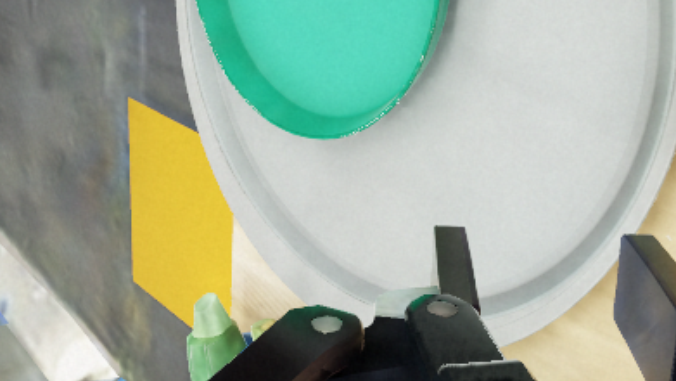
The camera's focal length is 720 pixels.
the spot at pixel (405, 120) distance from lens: 366 millimeters.
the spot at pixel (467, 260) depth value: 144 millimeters.
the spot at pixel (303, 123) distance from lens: 401 millimeters.
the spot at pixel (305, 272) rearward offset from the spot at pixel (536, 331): 113 millimeters.
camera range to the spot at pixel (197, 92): 473 millimeters.
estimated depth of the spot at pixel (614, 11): 273 millimeters.
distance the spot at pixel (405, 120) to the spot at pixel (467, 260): 228 millimeters.
